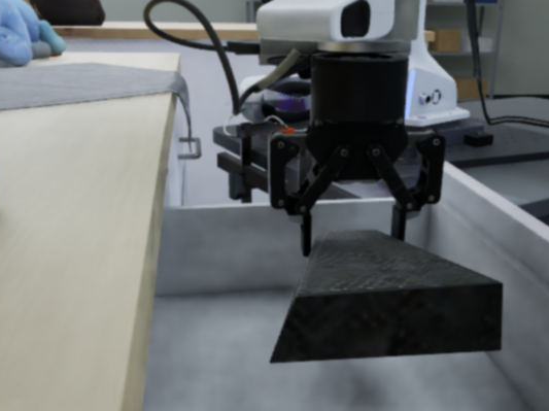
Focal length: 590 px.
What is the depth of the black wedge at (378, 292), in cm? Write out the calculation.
Actual size ≈ 12.8 cm
Edge pixels: (293, 297), (502, 285)
Size in pixels = √((502 − 293)² + (297 − 285)²) = 209 px
Distance from the camera = focal length × actual size / size in pixels = 590 × 12.8 / 209 = 36.1 cm
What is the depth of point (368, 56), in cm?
47.8
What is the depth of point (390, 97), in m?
0.436
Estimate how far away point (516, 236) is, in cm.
46.1
